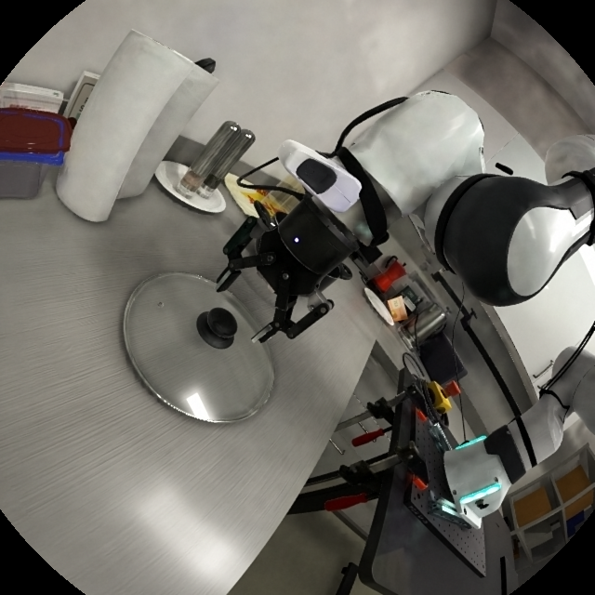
Q: From this vantage point, how far off is the stop button at column 441, row 398? (in centimetres)
A: around 54.3 cm
Q: From this vantage point, how far off is the glass pot lid at column 218, row 376? (in centimetres)
A: around 29.0 cm
Q: From this vantage point, how far off is the red lid at column 66, row 136? (in centimetres)
A: around 21.5 cm
Q: From this vantage point, how far off is the point at column 405, row 527? (in centimetres)
A: around 22.0 cm
Q: From this vantage point, how far off is the point at column 423, row 425? (in centimetres)
A: around 45.9 cm
